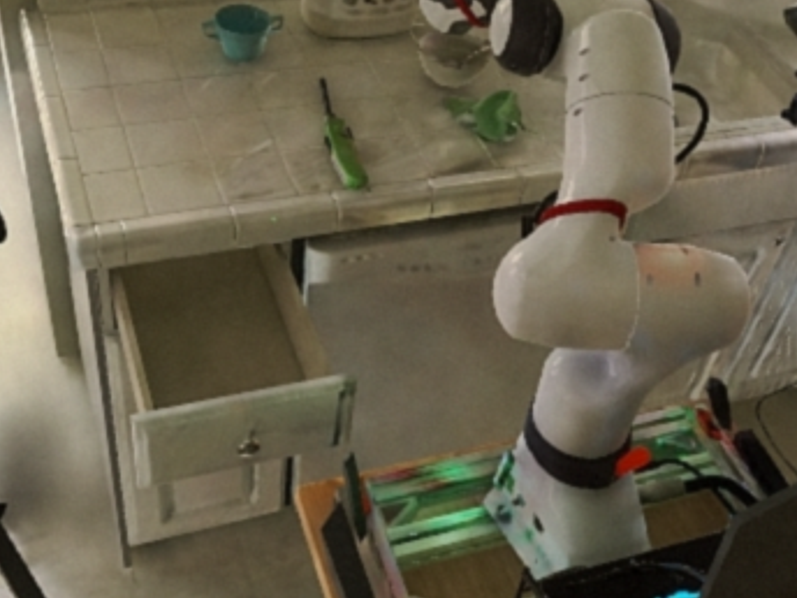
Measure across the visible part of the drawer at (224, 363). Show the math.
Physical size: about 26.7 cm
Edge pixels: (130, 377), (321, 349)
Apparent size = sqrt((321 - 130)^2 + (377 - 349)^2) = 193 px
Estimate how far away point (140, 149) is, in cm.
166.8
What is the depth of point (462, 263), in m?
1.81
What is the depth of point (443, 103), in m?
1.86
